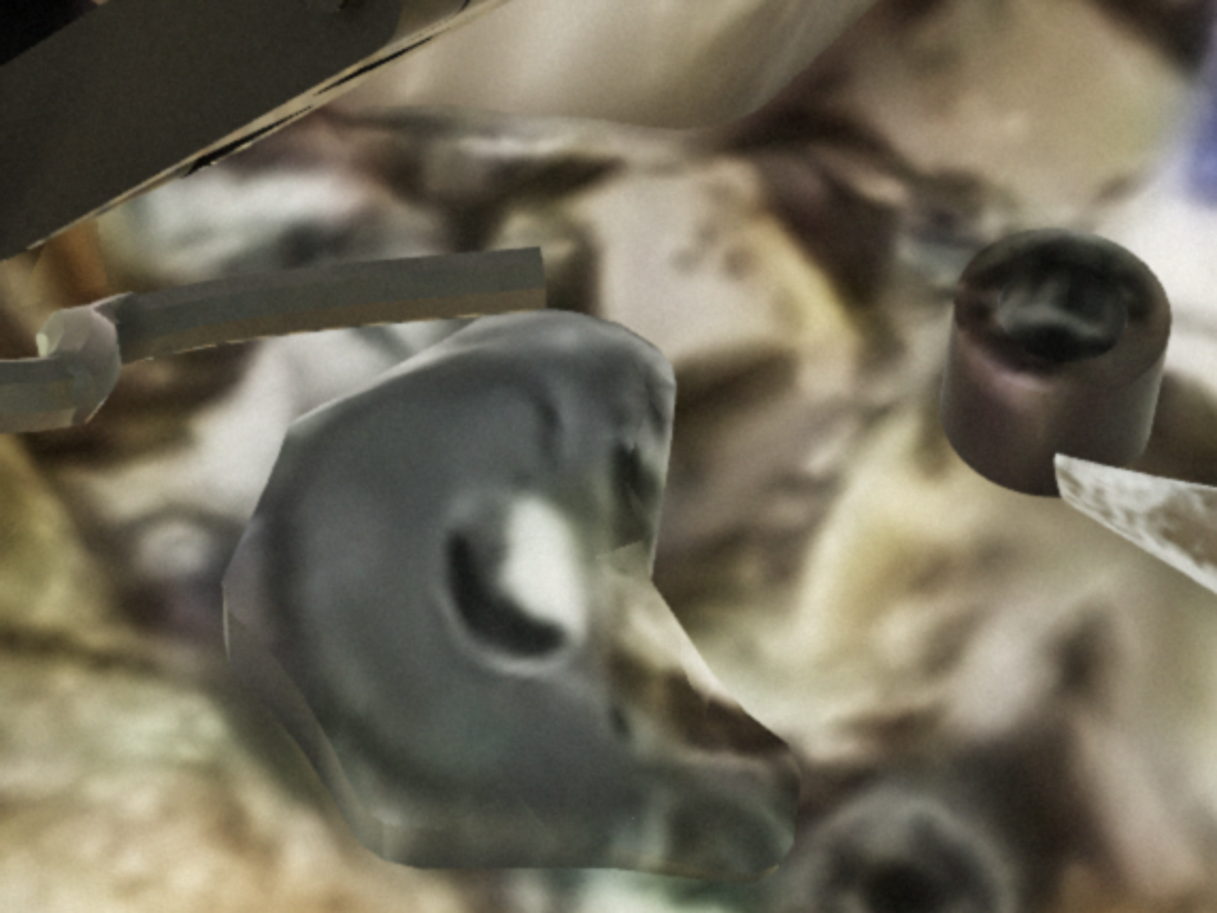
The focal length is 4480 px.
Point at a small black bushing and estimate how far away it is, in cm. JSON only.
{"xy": [1067, 313], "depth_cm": 51.0}
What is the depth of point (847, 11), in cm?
54.3
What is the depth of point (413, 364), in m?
0.504
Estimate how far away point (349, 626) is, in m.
0.479
